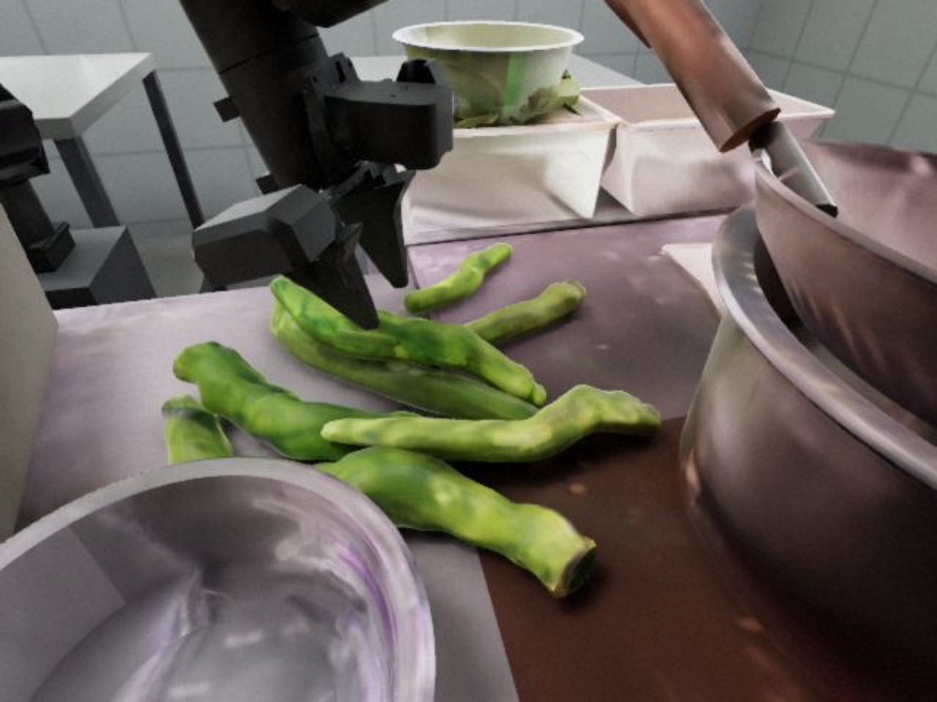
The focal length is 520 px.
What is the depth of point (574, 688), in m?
0.23
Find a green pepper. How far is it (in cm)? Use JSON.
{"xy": [302, 302], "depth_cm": 36.9}
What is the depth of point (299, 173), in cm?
27.7
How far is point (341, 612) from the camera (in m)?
0.24
